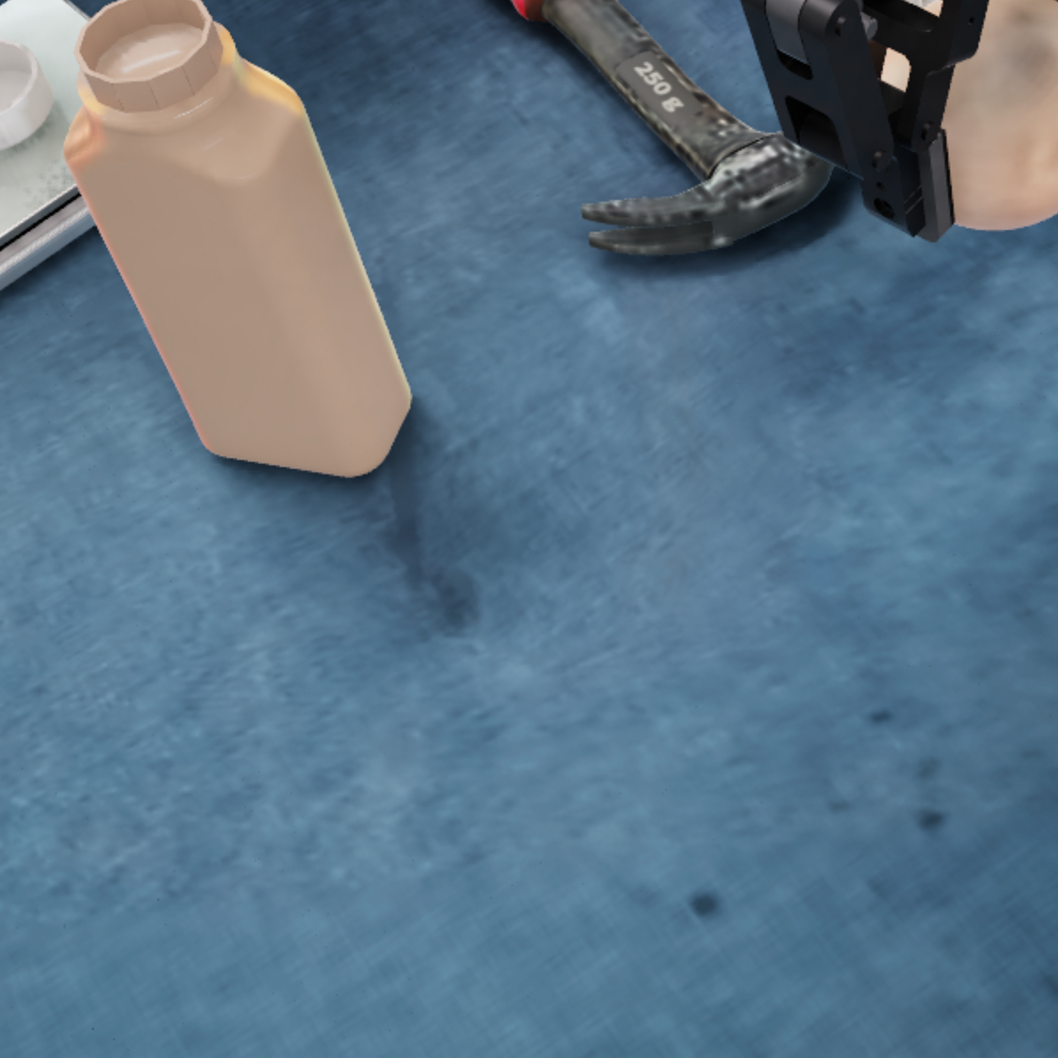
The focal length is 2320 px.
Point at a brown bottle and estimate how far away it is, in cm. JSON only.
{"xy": [232, 243], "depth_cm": 61.2}
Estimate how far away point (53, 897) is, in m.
0.617
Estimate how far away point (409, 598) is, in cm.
66.4
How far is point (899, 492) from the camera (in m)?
0.667
